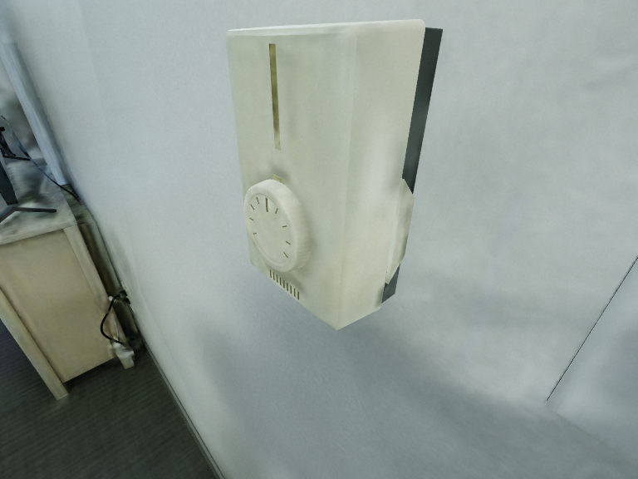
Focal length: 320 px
Tell me whether the surface at (x=39, y=340) is closer to the camera than the thermostat dial @ (x=286, y=244).
Answer:
nope
Tell me whether the surface at (x=305, y=149) is closer to the camera than the surface at (x=398, y=308).
Answer:
yep
Tell me whether the surface at (x=576, y=24) is closer to the camera than the surface at (x=202, y=308).
Answer:
yep
Tell me whether the surface at (x=220, y=120) is closer to the camera than the surface at (x=529, y=77).
Answer:
nope
Work out how far the surface at (x=305, y=149) is from the surface at (x=576, y=24). I need it in mm. Just the number.
Answer:
79
Q: distance between the thermostat dial @ (x=286, y=244) and the surface at (x=39, y=340)? I need it in mm. Just the number.
Answer:
1528
